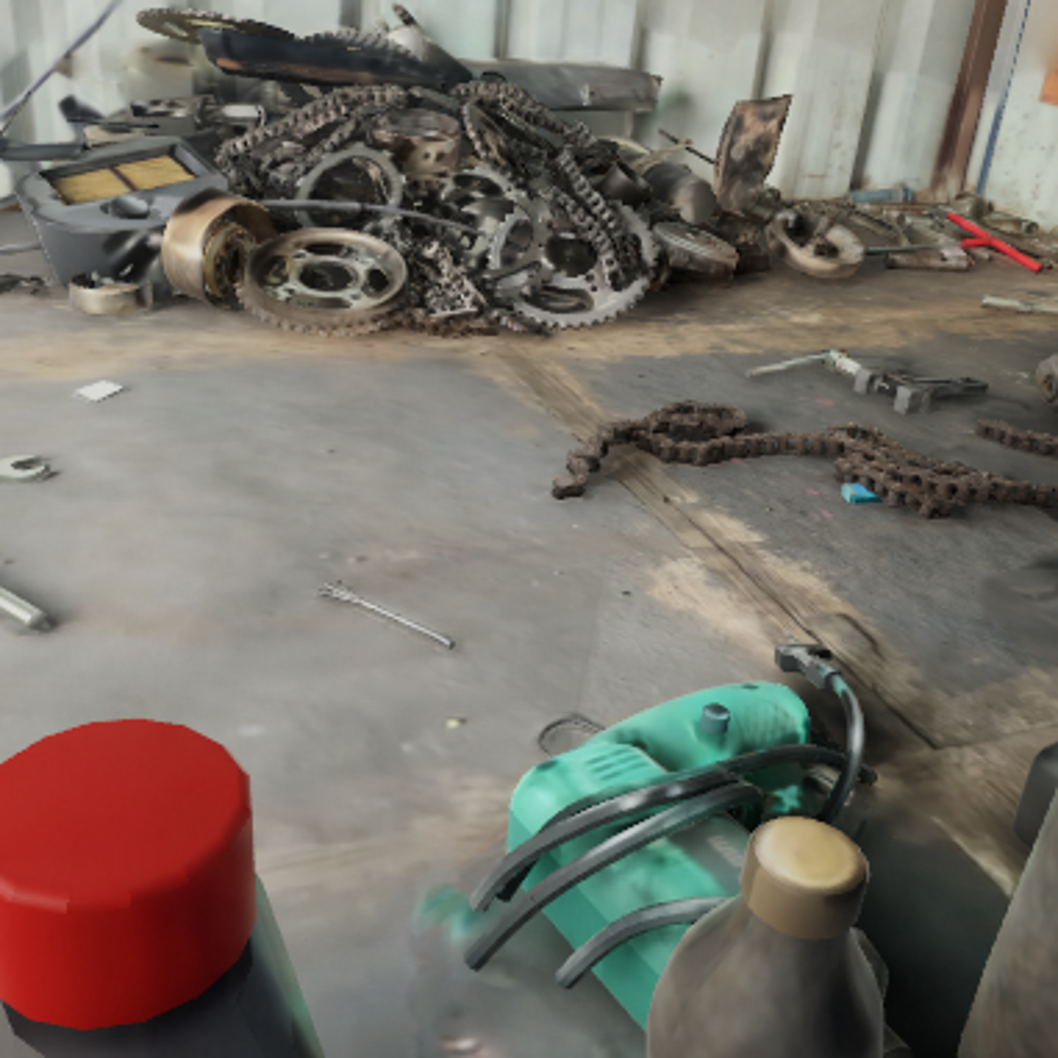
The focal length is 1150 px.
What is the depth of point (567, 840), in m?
0.400
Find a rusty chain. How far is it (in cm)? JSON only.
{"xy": [887, 456], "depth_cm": 84.1}
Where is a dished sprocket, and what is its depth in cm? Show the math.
Pixel: (367, 304)
Opposite edges: (233, 283), (421, 283)
Size in the image = 421 - 233 = 188 px
Actual size: about 18.0 cm
Distance = focal length * actual size / size in the image = 1150 * 18.0 / 188 = 110.1 cm
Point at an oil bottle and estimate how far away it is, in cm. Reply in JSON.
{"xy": [123, 945], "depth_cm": 14.1}
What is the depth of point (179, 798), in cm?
15.3
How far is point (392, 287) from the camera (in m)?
1.106
